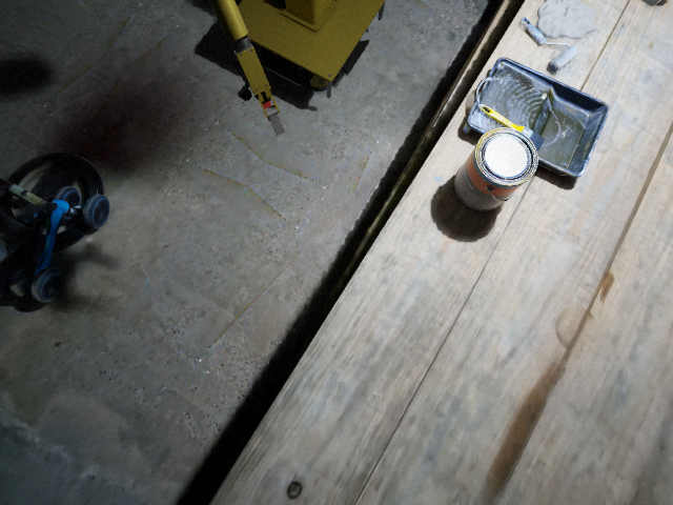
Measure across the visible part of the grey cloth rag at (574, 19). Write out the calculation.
Actual size ~ 17.5 cm
Endpoints: (539, 19), (594, 19)
Size in the image = 594 - 539 = 55 px
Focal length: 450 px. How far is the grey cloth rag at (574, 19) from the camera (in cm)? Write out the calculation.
Distance = focal length * actual size / size in the image = 450 * 17.5 / 55 = 143.2 cm
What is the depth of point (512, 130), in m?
1.097
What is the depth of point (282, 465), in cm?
104.5
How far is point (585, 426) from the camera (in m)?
1.100
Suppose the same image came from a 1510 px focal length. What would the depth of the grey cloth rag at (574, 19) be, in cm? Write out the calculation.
Distance = focal length * actual size / size in the image = 1510 * 17.5 / 55 = 480.5 cm
